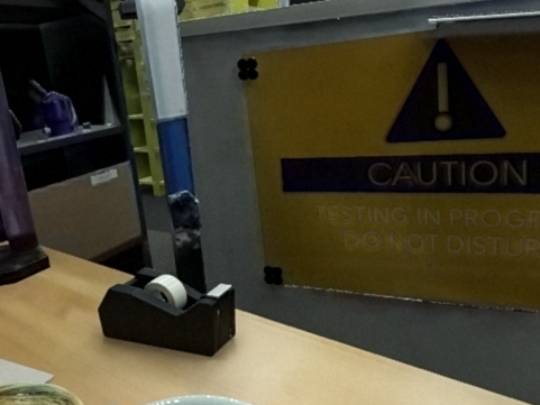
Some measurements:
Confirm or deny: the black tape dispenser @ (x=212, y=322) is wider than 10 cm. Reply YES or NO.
NO
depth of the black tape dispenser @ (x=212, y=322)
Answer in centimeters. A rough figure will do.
45 cm
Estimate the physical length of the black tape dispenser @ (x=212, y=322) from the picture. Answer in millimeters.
140 mm
